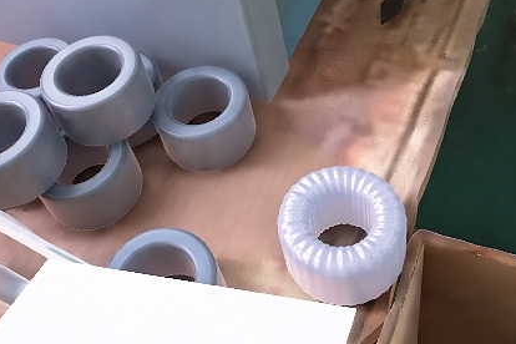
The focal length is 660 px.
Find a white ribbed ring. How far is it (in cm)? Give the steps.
Pixel: (373, 206)
Opposite edges: (342, 167), (342, 305)
Apparent size = 305 - 167 = 138 px
True size: about 7.1 cm
Distance = focal length * true size / apparent size = 660 * 7.1 / 138 = 34.0 cm
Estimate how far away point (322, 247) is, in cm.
32.1
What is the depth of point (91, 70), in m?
0.409
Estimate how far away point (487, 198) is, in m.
1.192
